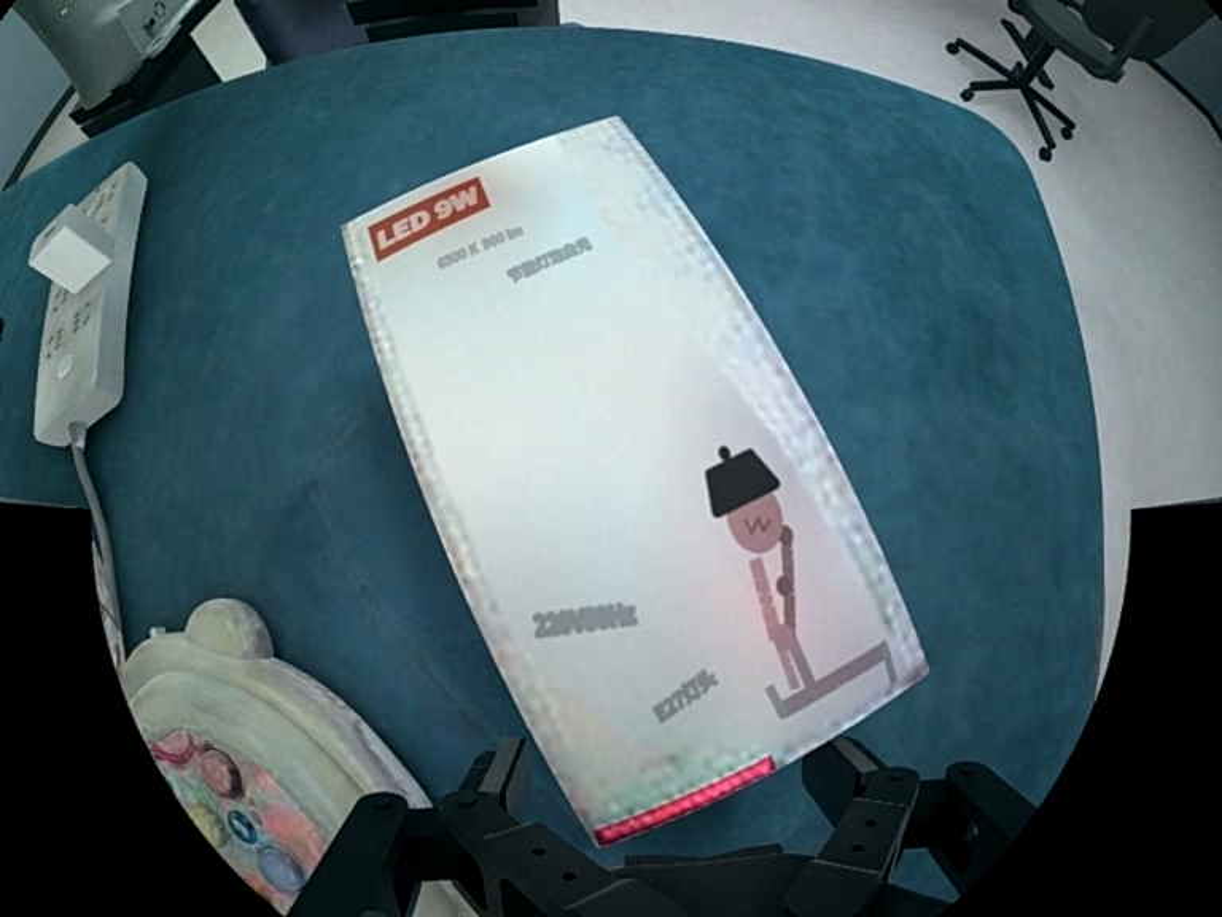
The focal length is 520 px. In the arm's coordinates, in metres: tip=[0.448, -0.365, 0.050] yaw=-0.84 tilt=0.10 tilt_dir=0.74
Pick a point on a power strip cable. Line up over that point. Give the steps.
Power strip cable: at (86, 486)
Where the gripper would land: (654, 708)
Error right in the picture ~ -0.349 m
Error up in the picture ~ 0.089 m
Picture right, in the arm's axes = (cos(yaw), sin(yaw)) = (cos(-0.84), sin(-0.84)) = (0.667, -0.745)
Picture up, in the arm's axes = (-sin(yaw), cos(yaw)) = (0.745, 0.667)
Move = error right * picture right + error up * picture up = -0.349 * (0.667, -0.745) + 0.089 * (0.745, 0.667) = (-0.166, 0.319) m
Target = tip + move = (0.448, -0.365) + (-0.166, 0.319) = (0.282, -0.046) m
Length of the move = sqrt((-0.166)**2 + 0.319**2) = 0.360 m
Lined up before moving (within 0.02 m)? 0.360 >= 0.02, so no
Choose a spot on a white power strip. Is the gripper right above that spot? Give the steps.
White power strip: at (91, 389)
Where the gripper would land: (654, 708)
Error right in the picture ~ -0.339 m
Error up in the picture ~ 0.147 m
Picture right, in the arm's axes = (cos(yaw), sin(yaw)) = (cos(-0.84), sin(-0.84)) = (0.667, -0.745)
Picture up, in the arm's axes = (-sin(yaw), cos(yaw)) = (0.745, 0.667)
Move = error right * picture right + error up * picture up = -0.339 * (0.667, -0.745) + 0.147 * (0.745, 0.667) = (-0.117, 0.351) m
Target = tip + move = (0.448, -0.365) + (-0.117, 0.351) = (0.331, -0.014) m
Length of the move = sqrt((-0.117)**2 + 0.351**2) = 0.370 m
Lined up (within 0.02 m)? 0.370 >= 0.02, so no
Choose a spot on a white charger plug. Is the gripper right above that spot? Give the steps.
White charger plug: at (73, 245)
Where the gripper would land: (654, 708)
Error right in the picture ~ -0.372 m
Error up in the picture ~ 0.240 m
Picture right, in the arm's axes = (cos(yaw), sin(yaw)) = (cos(-0.84), sin(-0.84)) = (0.667, -0.745)
Picture up, in the arm's axes = (-sin(yaw), cos(yaw)) = (0.745, 0.667)
Move = error right * picture right + error up * picture up = -0.372 * (0.667, -0.745) + 0.240 * (0.745, 0.667) = (-0.069, 0.437) m
Target = tip + move = (0.448, -0.365) + (-0.069, 0.437) = (0.379, 0.072) m
Length of the move = sqrt((-0.069)**2 + 0.437**2) = 0.442 m
Lined up (within 0.02 m)? 0.442 >= 0.02, so no
